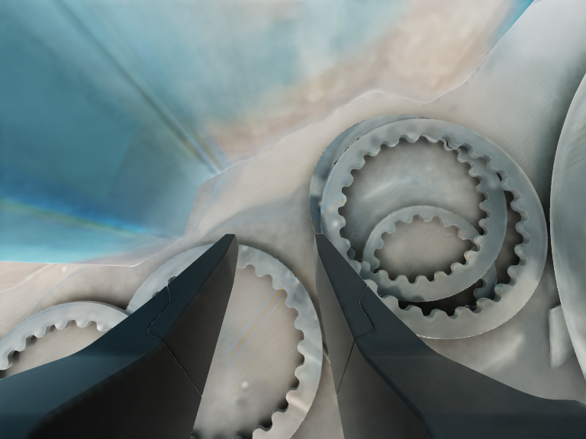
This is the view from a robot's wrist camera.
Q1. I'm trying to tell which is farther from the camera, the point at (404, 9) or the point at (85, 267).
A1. The point at (85, 267)

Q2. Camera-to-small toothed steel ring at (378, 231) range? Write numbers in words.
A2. One hundred thirty-five millimetres

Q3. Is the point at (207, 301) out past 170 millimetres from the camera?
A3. No

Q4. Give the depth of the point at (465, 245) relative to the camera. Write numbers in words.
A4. One hundred thirty-six millimetres

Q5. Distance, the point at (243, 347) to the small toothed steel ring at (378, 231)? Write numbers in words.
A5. One hundred four millimetres

